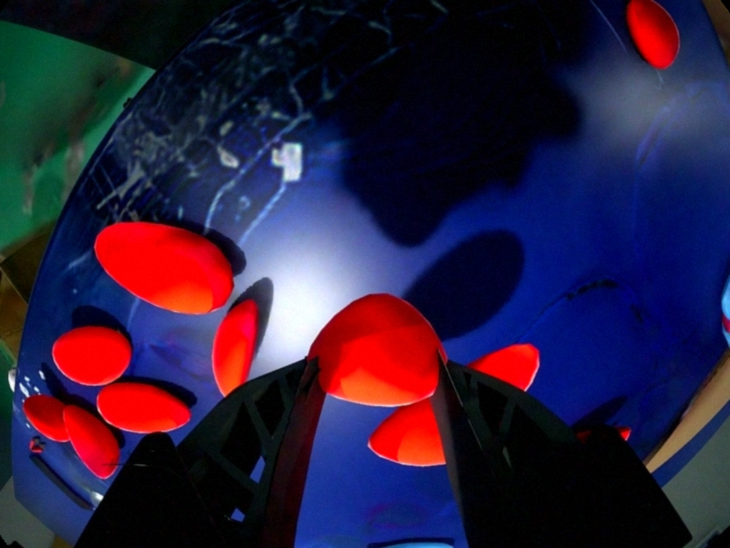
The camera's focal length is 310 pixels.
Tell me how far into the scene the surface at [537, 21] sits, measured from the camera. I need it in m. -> 0.124 m, roughly.
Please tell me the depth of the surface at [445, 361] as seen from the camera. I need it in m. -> The surface at [445, 361] sits about 0.088 m away.
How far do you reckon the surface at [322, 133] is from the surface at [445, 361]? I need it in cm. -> About 12.4 cm.
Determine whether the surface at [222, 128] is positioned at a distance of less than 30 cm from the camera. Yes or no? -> yes
